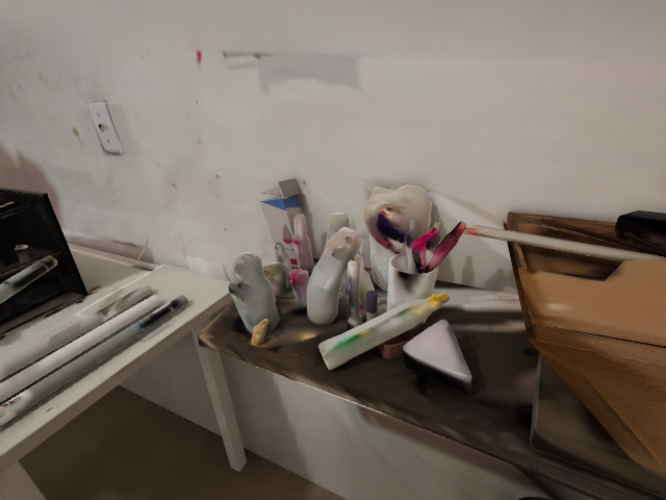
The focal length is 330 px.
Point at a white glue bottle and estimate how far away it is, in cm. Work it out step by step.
Position in the image: (352, 339)
Edge pixels: (322, 358), (448, 295)
Size in pixels = sqrt((448 - 322)**2 + (358 - 295)**2) = 141 px
Physical size ~ 17.4 cm
Depth = focal length * physical size / size in pixels = 330 * 17.4 / 141 = 40.7 cm
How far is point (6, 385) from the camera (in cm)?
52.0
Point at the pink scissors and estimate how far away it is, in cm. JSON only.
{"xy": [417, 250], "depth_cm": 42.6}
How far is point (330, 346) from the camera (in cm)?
38.7
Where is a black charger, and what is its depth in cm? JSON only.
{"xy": [641, 231], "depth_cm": 37.1}
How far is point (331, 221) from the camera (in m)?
0.51
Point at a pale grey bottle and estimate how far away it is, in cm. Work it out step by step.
Position in the image: (246, 281)
Edge pixels: (234, 300), (271, 286)
Size in pixels = sqrt((271 - 234)**2 + (300 - 286)**2) = 40 px
Physical size ~ 5.3 cm
Depth = focal length * physical size / size in pixels = 330 * 5.3 / 40 = 43.7 cm
